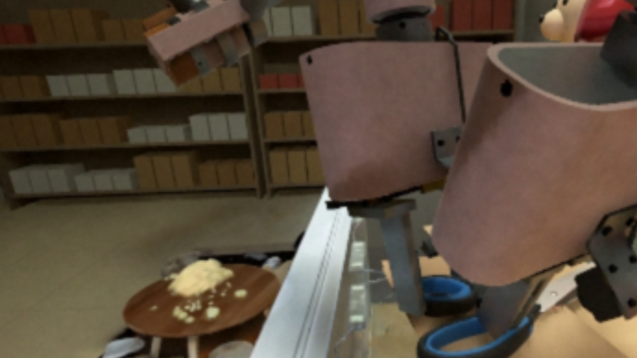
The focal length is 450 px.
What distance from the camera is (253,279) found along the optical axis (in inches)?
81.95

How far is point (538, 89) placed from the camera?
12.6 cm

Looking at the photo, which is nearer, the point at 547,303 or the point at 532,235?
the point at 532,235

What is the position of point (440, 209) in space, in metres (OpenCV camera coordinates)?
(0.051, 0.013, 0.179)

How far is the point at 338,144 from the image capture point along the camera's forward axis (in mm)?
251

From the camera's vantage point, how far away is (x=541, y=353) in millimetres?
239

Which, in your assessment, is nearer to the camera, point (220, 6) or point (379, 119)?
point (379, 119)

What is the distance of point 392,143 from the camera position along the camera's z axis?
254 millimetres

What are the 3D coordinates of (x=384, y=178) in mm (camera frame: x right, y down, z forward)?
(39, 0, 252)

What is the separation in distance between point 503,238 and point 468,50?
0.573 feet

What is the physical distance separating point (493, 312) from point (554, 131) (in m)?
0.156

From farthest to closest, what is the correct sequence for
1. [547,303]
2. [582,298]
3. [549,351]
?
[547,303], [549,351], [582,298]

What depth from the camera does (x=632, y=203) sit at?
0.178 metres

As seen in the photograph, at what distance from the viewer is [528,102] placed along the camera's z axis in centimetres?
12.7

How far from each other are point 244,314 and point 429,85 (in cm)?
165.1

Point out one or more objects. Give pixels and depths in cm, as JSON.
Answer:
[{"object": "low round stand", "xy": [152, 314], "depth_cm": 185.6}, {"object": "flat tan rectangular sheet", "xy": [552, 344], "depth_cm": 24.5}]

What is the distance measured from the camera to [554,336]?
251 millimetres

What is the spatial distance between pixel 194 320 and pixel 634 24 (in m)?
1.826
